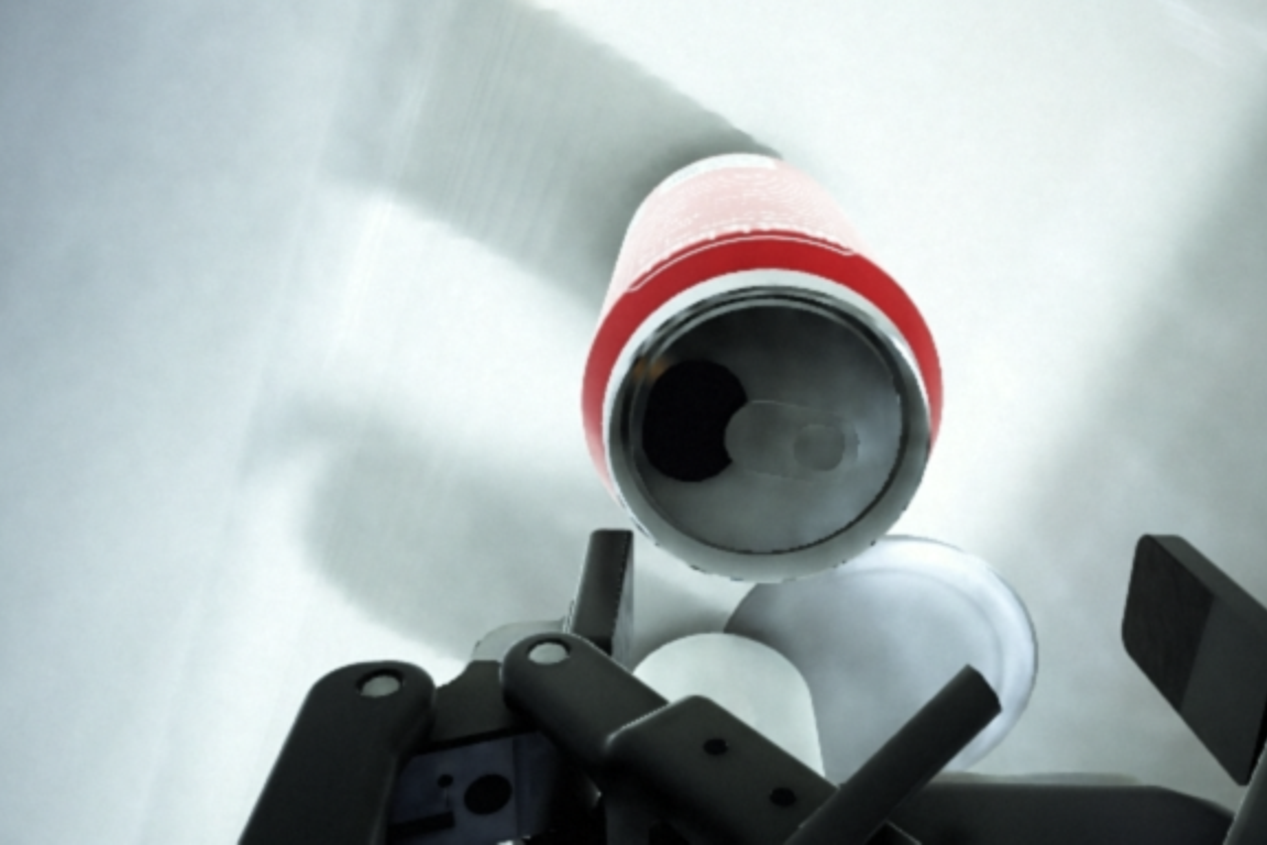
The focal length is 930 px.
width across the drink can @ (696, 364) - 6 cm
